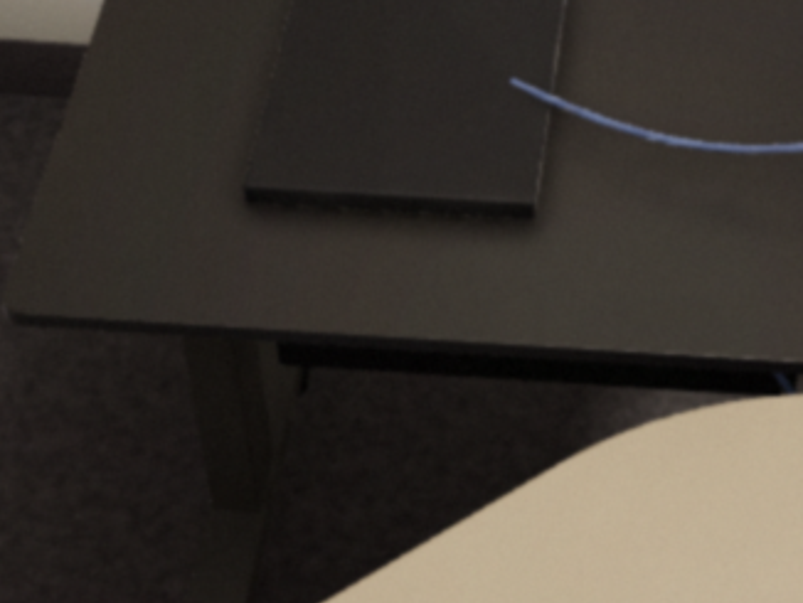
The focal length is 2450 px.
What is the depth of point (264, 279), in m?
2.035
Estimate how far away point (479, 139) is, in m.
2.123
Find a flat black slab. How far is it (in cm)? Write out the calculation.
Location: (375, 60)
Edge pixels: (273, 68), (554, 85)
Apparent size = √((554 − 273)² + (85 − 68)²) = 282 px
Actual size ≈ 25.1 cm
Depth = focal length × actual size / apparent size = 2450 × 25.1 / 282 = 218.1 cm
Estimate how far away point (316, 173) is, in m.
2.091
